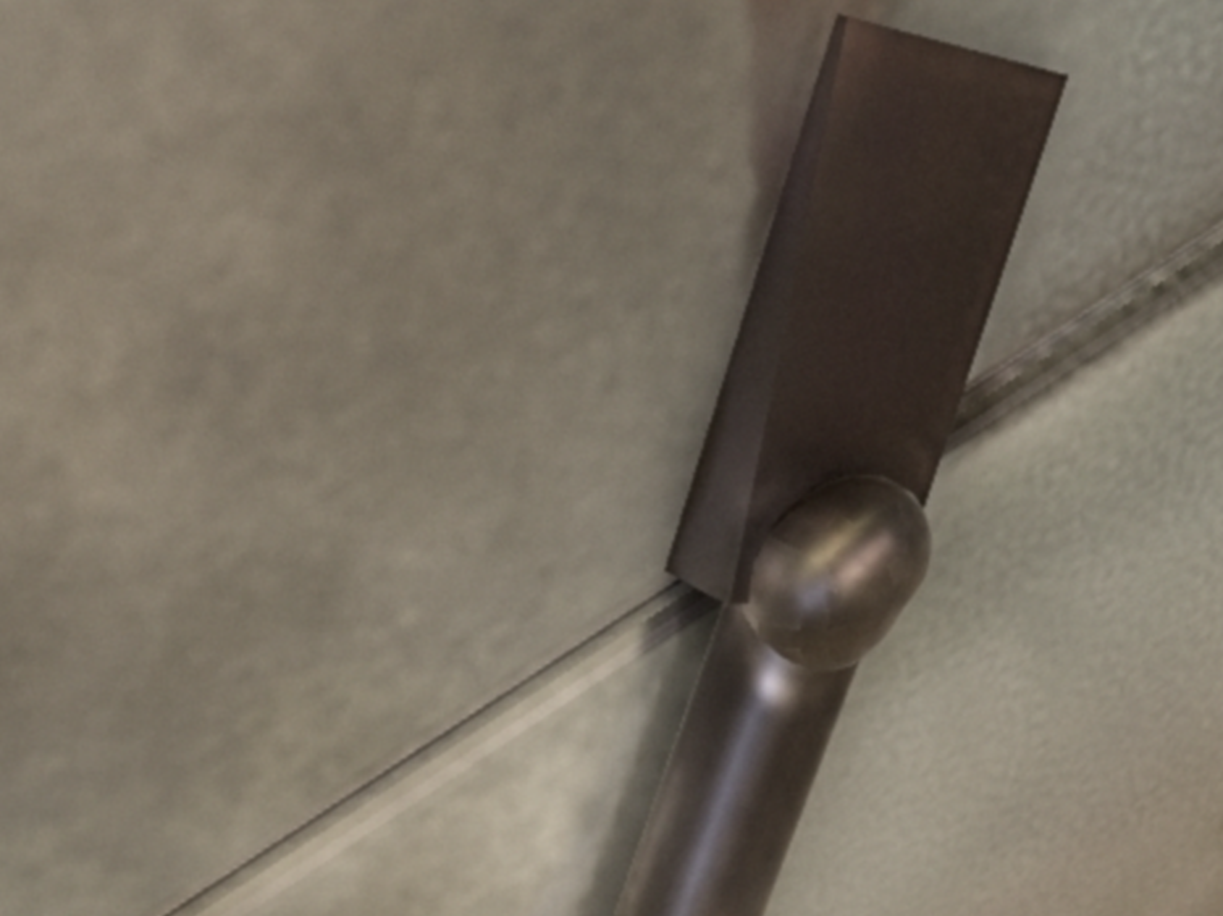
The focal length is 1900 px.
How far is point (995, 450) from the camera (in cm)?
21.9
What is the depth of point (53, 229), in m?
0.15
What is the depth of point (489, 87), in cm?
16.7
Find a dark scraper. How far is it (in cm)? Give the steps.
Pixel: (830, 366)
Endpoints: (677, 525), (911, 598)
Apparent size = sqrt((911 - 677)**2 + (598 - 525)**2) = 245 px
True size ~ 2.5 cm
Depth = focal length * true size / apparent size = 1900 * 2.5 / 245 = 19.4 cm
